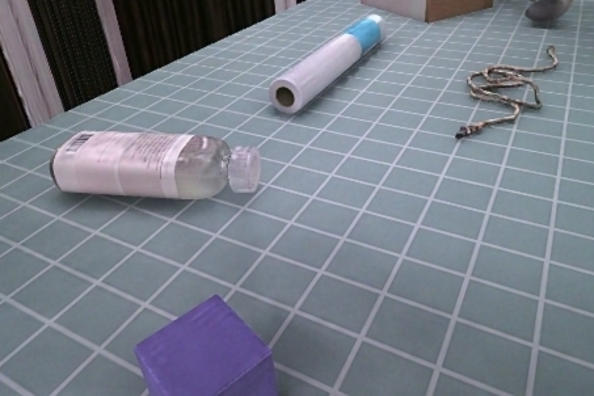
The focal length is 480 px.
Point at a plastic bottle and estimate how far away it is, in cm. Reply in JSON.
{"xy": [164, 172], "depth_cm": 40.2}
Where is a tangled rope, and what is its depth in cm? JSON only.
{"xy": [513, 117], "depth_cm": 52.2}
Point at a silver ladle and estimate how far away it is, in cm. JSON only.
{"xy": [556, 3], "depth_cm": 78.9}
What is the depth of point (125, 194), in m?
0.424
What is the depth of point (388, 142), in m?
0.499
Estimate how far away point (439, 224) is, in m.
0.380
